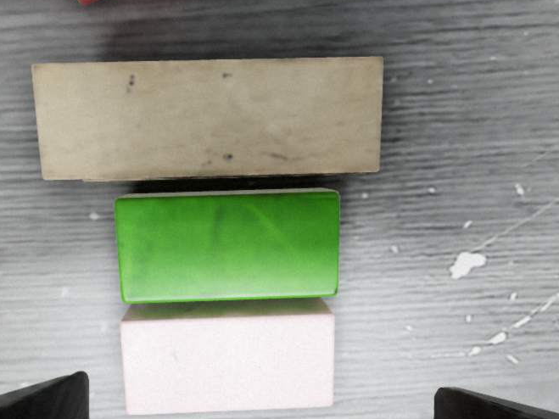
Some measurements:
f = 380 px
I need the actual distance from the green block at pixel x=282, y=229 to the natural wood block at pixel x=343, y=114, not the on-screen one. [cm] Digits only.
3.3

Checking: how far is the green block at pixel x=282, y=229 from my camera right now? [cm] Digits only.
10.2

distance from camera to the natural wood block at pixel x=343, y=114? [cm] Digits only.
8.6

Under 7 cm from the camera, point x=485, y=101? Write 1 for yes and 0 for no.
0

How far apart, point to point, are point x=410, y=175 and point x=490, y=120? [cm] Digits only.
2.8

